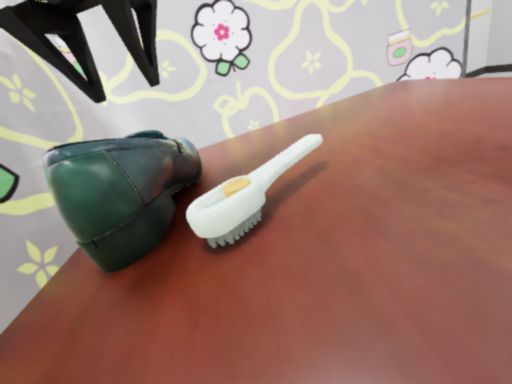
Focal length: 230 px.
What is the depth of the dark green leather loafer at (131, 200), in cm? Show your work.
Physical size: about 10.6 cm
Endpoints: (114, 138), (147, 253)
Size in pixels = sqrt((147 - 114)^2 + (253 - 138)^2) = 120 px
Depth = focal length * physical size / size in pixels = 230 * 10.6 / 120 = 20.3 cm
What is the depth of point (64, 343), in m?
0.150
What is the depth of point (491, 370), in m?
0.080
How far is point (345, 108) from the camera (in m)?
0.454
